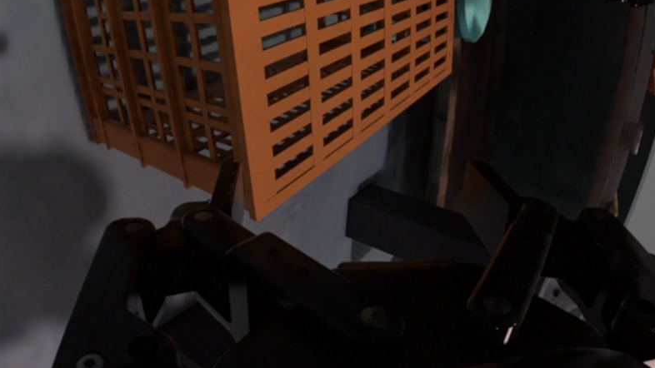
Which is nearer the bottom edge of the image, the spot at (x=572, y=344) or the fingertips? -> the spot at (x=572, y=344)
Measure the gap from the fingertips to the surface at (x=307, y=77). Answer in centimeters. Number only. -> 20.8
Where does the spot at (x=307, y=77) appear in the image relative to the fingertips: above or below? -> above
